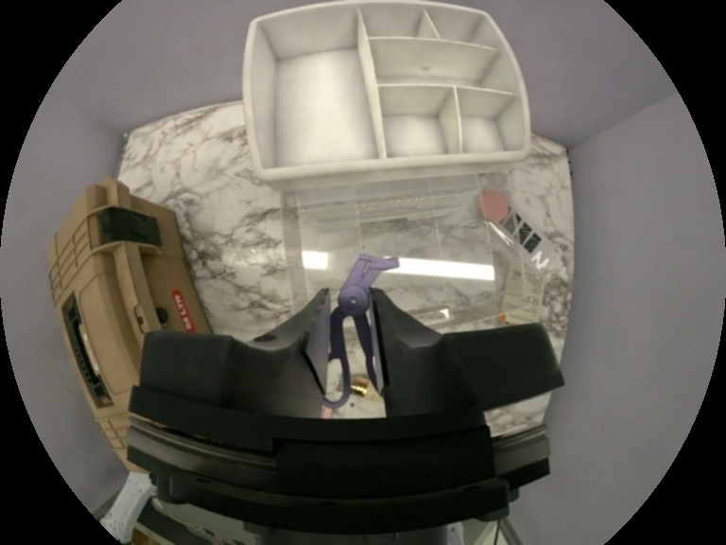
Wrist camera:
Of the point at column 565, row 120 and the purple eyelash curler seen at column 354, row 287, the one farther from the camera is the point at column 565, row 120.
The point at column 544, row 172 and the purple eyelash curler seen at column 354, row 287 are 51.5 cm apart.
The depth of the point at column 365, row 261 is 14.9 cm.
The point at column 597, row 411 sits 28.9 cm from the camera.
